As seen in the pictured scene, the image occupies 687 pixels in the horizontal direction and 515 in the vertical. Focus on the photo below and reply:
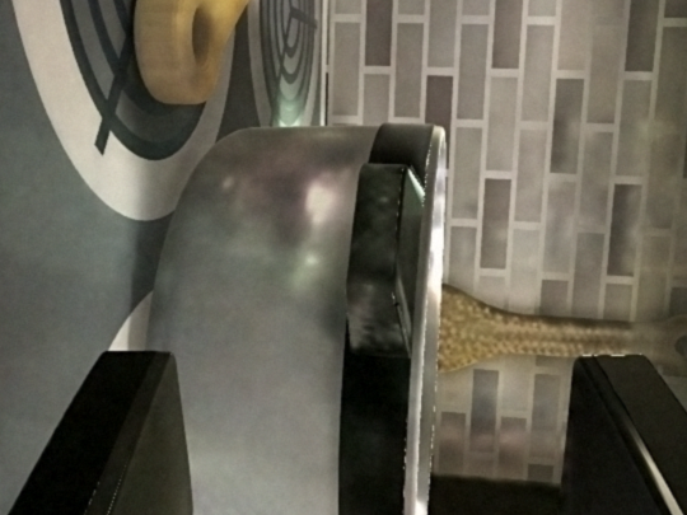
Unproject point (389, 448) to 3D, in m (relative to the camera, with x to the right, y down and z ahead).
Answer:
(0.009, 0.036, 0.153)

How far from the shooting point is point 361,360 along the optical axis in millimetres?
154

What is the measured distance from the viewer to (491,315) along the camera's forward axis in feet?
1.21

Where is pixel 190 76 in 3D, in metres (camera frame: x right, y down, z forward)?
(-0.031, -0.036, 0.160)

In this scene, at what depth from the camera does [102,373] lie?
74 mm

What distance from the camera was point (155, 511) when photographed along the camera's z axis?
7.0cm

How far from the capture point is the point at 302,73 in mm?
315

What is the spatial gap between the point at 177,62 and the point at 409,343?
0.07 m

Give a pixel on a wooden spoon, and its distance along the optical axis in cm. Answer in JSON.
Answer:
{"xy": [186, 59], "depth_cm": 15.7}

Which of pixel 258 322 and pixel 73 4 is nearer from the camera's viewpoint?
pixel 73 4

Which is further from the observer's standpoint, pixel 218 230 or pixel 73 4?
pixel 218 230

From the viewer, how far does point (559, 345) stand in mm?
365

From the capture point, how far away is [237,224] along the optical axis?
0.17m

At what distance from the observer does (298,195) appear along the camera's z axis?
17.0 centimetres

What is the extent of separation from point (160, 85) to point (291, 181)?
34 millimetres

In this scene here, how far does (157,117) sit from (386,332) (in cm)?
7.0

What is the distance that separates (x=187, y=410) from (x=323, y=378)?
29mm

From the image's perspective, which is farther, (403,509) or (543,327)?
(543,327)
